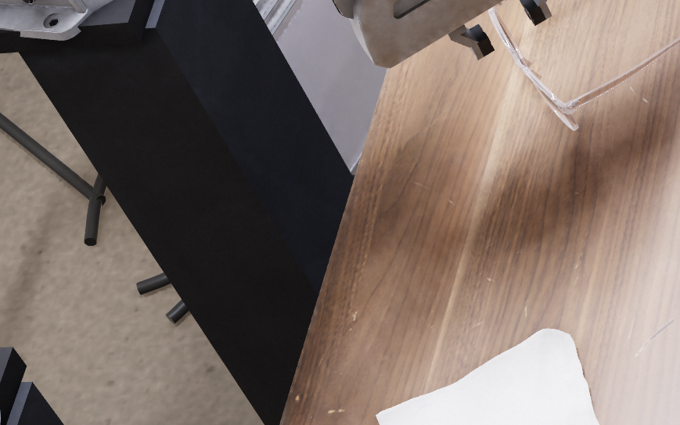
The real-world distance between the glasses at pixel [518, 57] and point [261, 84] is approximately 1.5 feet.
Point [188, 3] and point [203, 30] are 0.1 feet apart.
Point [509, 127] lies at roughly 7.8 feet from the camera.
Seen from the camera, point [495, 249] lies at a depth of 7.5 feet.
